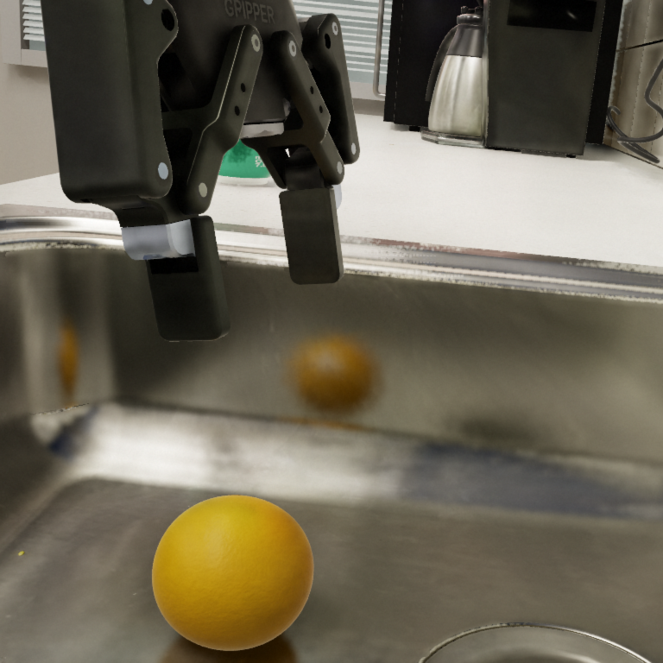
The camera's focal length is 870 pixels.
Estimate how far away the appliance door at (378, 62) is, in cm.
171.2
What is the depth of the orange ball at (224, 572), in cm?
32.8
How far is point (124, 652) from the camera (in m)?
0.34
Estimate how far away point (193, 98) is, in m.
0.27
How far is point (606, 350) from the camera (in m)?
0.47
